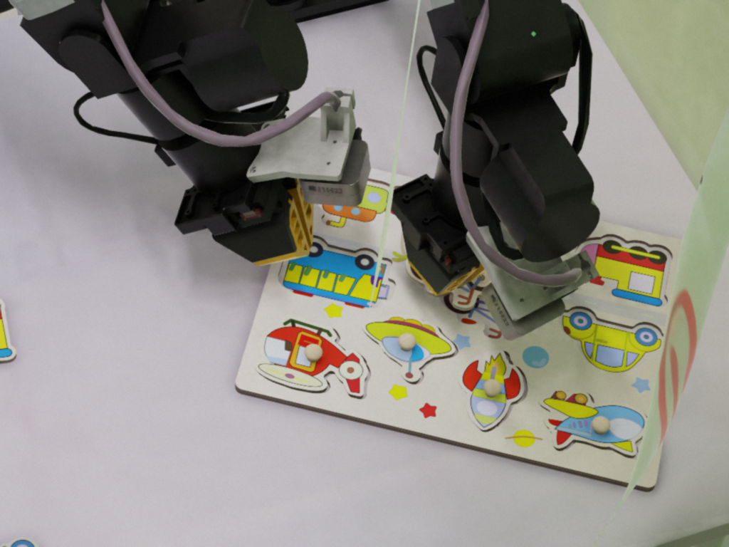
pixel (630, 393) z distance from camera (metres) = 1.7
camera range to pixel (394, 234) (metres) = 1.8
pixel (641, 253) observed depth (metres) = 1.8
